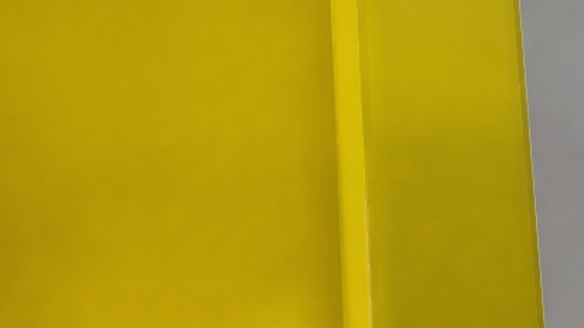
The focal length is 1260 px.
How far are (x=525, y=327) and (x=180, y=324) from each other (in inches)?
3.17

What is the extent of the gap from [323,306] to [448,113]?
2.87 inches

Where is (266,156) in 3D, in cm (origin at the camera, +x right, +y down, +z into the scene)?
(-0.3, -0.1, 16.6)

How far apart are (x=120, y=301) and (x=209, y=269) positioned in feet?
0.040

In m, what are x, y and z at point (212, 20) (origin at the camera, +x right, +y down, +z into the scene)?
(-0.011, -0.019, 0.171)

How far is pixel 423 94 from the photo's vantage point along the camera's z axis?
0.091m

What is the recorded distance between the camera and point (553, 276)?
27.4 cm

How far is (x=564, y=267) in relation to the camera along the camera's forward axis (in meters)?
0.274

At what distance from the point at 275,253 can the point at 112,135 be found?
2.7 cm

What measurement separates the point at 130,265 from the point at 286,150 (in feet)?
0.083

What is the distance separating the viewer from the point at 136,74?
170mm

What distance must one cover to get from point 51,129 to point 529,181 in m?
0.093

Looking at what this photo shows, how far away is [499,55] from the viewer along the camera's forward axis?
0.092 meters

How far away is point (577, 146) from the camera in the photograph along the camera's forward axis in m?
0.281

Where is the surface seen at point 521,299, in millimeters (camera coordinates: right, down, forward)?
(16, 9, 87)

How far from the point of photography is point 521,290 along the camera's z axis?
0.087 meters

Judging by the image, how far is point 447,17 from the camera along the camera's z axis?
93 millimetres

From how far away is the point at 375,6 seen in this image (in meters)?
0.093
